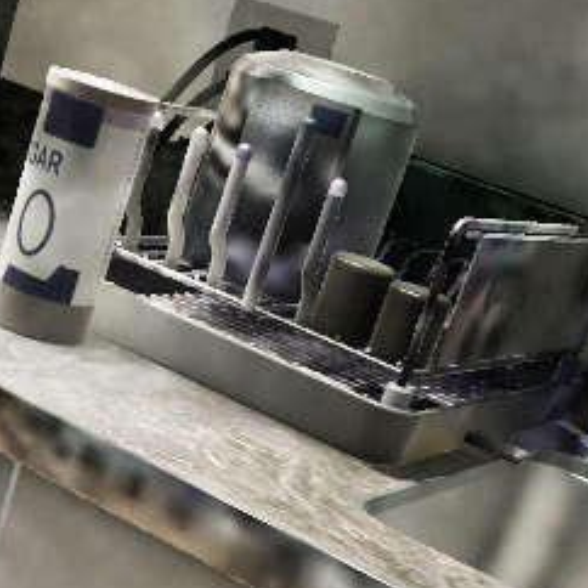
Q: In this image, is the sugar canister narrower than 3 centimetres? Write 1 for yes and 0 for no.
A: 0
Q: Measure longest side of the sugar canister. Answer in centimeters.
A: 18.0 centimetres.
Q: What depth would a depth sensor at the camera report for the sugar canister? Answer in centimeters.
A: 101.1 centimetres.
